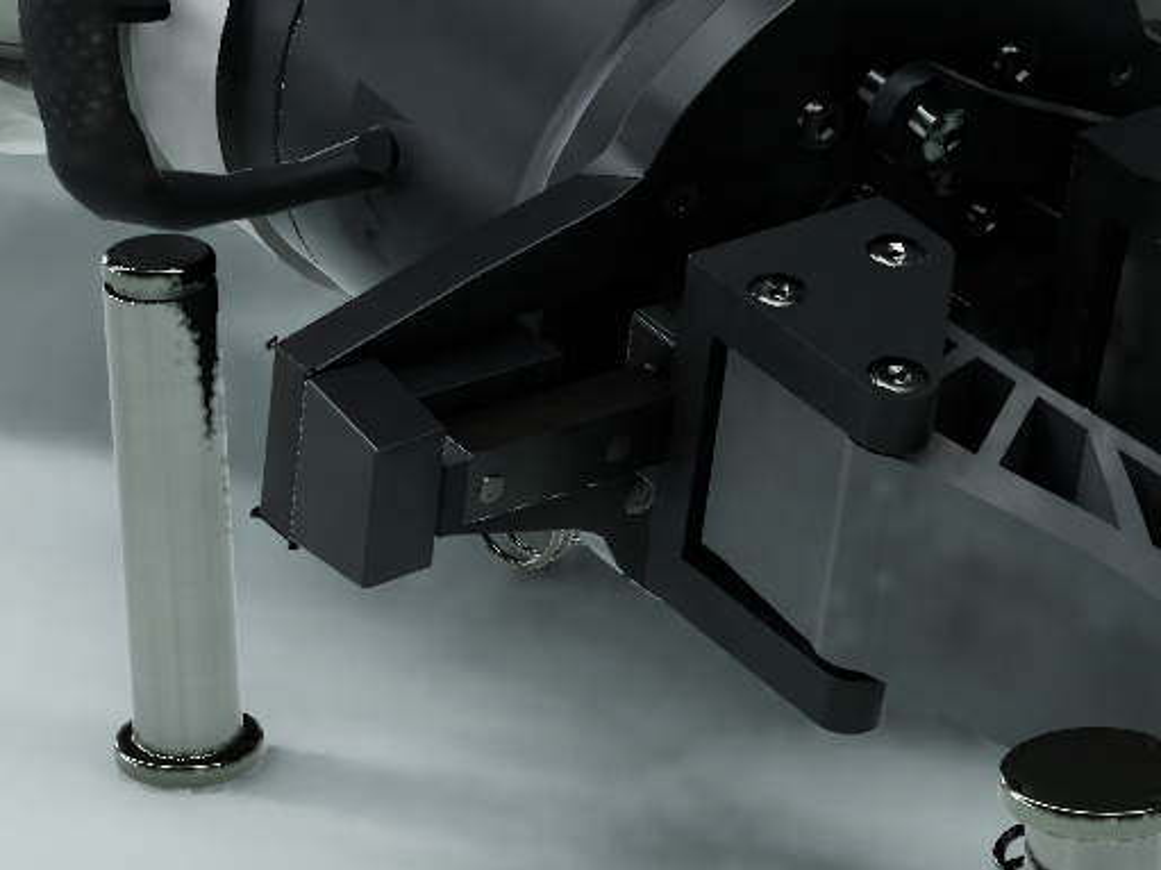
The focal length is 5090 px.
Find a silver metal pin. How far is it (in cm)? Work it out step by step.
Pixel: (207, 730)
Edges: (177, 234), (190, 790)
Size in pixels = √((190 - 177)² + (790 - 234)²) = 556 px
Actual size ≈ 6.0 cm
Distance = focal length · actual size / size in pixels = 5090 · 6.0 / 556 = 54.9 cm
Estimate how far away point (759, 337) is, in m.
0.48
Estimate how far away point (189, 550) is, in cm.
53.3
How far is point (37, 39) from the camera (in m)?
0.50
